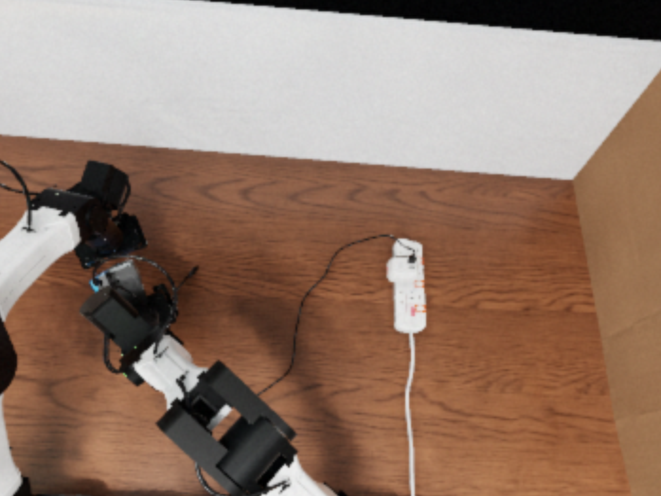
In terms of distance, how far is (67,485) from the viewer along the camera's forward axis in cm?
83.9

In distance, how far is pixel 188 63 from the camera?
946mm

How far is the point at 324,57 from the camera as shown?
0.92 meters

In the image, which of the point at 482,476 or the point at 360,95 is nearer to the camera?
the point at 482,476

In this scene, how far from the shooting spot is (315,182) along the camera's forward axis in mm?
1145

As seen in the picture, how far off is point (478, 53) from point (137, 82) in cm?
65.7

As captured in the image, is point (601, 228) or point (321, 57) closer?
point (321, 57)

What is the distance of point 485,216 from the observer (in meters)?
1.13

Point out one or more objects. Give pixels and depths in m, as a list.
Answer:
- white power strip (406, 303): 0.993 m

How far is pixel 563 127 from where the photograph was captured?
3.392 feet

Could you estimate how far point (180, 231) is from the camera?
107.1 cm

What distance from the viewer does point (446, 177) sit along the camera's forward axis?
1171mm

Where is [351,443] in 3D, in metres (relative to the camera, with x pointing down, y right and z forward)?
(0.369, 0.042, 0.889)

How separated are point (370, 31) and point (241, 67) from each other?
25.4 cm

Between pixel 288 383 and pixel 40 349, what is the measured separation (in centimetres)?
48.0

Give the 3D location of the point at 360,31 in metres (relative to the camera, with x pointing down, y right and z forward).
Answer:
(-0.373, 0.056, 0.861)

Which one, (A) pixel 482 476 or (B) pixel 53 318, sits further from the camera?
(B) pixel 53 318

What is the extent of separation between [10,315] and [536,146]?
1158mm
